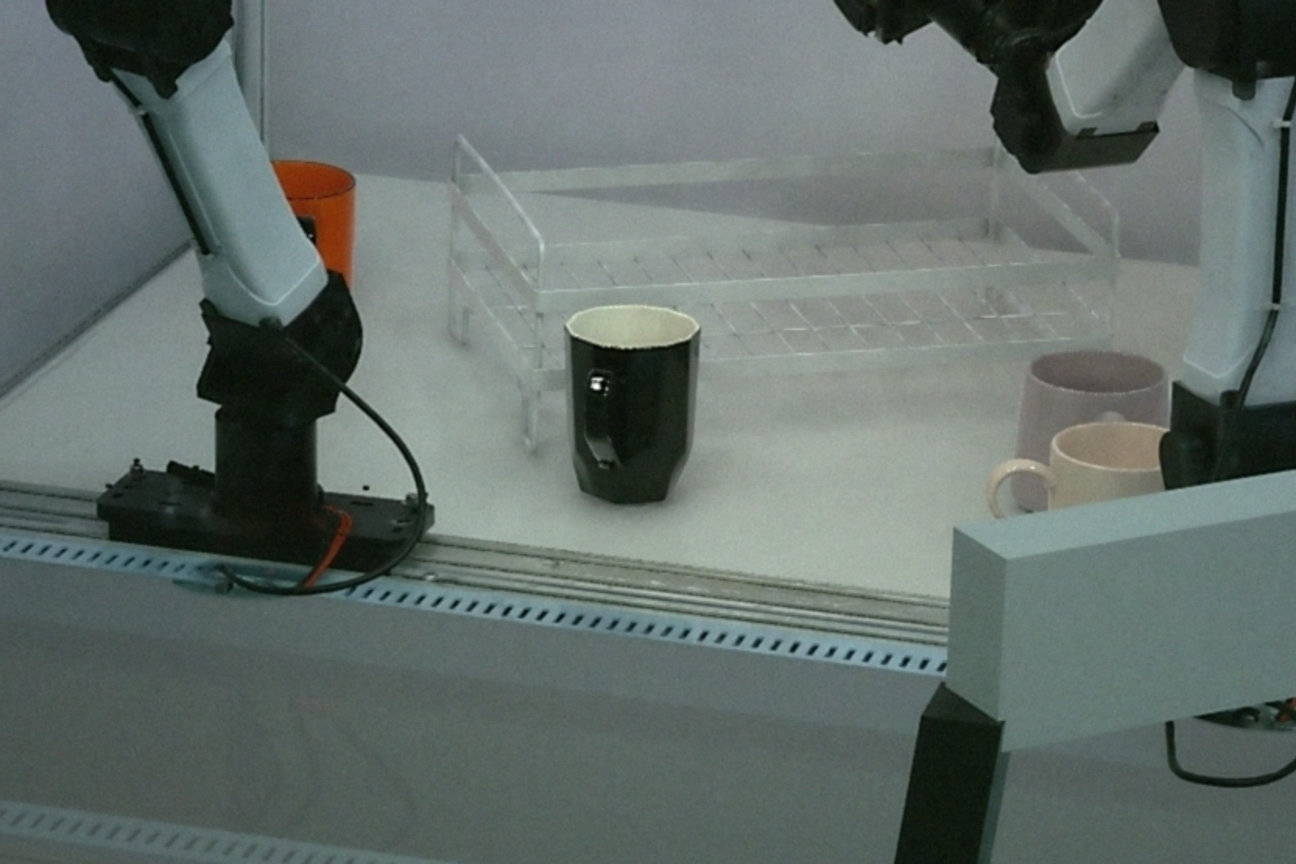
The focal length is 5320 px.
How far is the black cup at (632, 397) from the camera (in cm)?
347.6
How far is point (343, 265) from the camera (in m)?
3.69
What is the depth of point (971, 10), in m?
3.30
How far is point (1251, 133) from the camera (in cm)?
302.2
